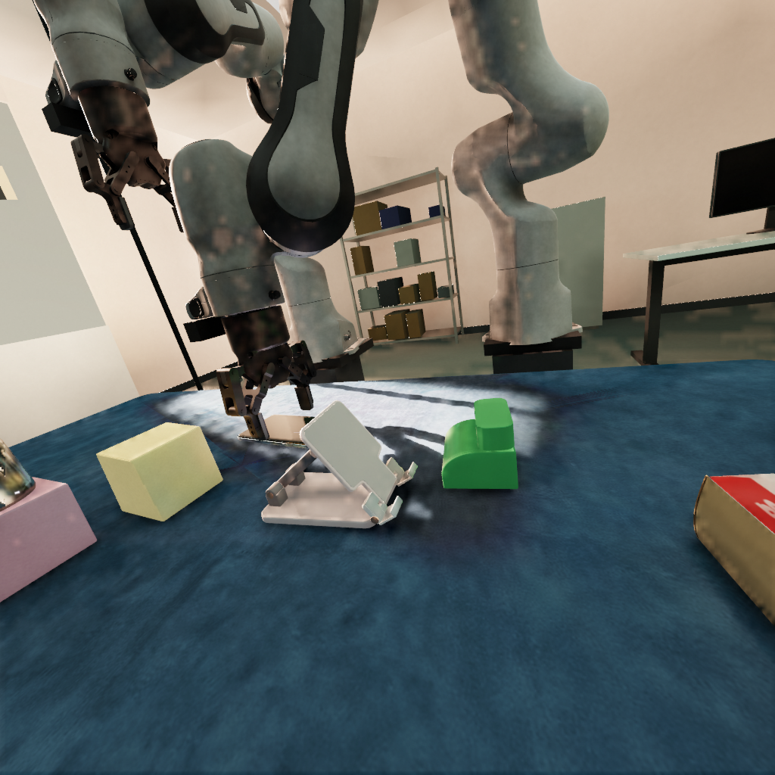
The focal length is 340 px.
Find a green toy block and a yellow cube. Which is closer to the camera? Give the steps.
Green toy block: pixel (491, 467), depth ≈ 28.0 cm
Yellow cube: pixel (172, 482), depth ≈ 33.7 cm
Comparison: 28.0 < 33.7
Closer to the camera: green toy block
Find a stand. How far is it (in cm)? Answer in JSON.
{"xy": [359, 505], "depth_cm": 28.5}
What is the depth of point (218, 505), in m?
0.340
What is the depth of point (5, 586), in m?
0.267
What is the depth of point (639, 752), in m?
0.129
